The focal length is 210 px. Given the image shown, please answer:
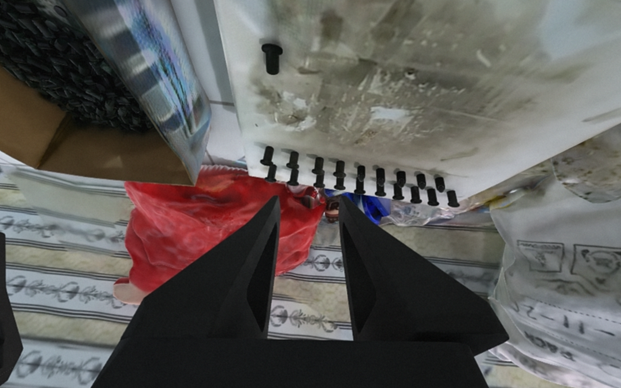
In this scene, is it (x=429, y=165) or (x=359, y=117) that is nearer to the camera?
(x=359, y=117)

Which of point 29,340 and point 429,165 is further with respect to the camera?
point 29,340

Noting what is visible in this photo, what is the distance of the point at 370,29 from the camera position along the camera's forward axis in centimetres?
12.6

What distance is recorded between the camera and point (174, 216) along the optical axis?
43.0 cm

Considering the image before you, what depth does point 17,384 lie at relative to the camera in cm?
37.2

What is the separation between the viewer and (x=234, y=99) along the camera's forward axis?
176 millimetres

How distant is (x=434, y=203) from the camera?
0.268m

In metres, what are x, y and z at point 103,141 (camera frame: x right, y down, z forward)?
(-0.340, -0.085, 0.324)

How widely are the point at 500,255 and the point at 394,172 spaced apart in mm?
590

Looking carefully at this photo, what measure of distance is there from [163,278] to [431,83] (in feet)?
1.933

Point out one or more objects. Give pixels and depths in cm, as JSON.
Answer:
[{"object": "black peg", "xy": [273, 61], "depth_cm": 13.7}]

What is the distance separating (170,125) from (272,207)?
0.209 m

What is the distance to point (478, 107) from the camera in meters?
0.168

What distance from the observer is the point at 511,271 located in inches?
15.55

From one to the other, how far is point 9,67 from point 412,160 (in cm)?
49.7

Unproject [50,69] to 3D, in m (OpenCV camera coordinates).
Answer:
(-0.318, -0.151, 0.241)

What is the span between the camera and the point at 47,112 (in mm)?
303

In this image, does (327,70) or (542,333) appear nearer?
(327,70)
